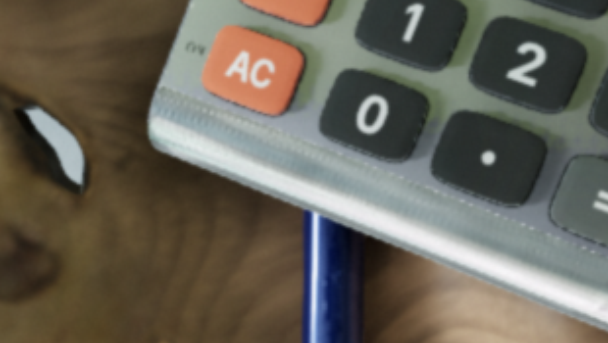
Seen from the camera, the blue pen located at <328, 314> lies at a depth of 165 mm.
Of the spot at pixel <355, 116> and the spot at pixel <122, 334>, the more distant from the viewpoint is the spot at pixel <122, 334>.
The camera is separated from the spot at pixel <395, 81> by 142 mm.
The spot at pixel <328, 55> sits 143 mm from the camera.
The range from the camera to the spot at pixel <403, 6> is 140 mm.
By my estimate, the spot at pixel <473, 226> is 139 mm from the camera.
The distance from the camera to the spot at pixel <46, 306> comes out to 159 mm.
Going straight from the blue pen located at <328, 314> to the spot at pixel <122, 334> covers 36 mm.
